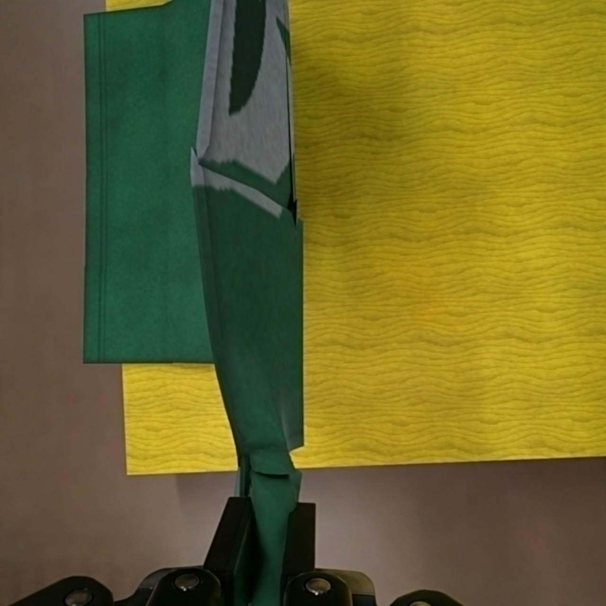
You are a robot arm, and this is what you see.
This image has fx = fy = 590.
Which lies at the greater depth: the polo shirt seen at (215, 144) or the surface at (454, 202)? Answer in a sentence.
Of the polo shirt seen at (215, 144) and the surface at (454, 202), the more distant from the viewpoint is the surface at (454, 202).
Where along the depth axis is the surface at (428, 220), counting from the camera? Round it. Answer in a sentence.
Seen from the camera, the surface at (428, 220) lies at a depth of 45 centimetres.
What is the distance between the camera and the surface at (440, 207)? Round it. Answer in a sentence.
Along the camera's viewing axis, the surface at (440, 207) is 45 centimetres out.
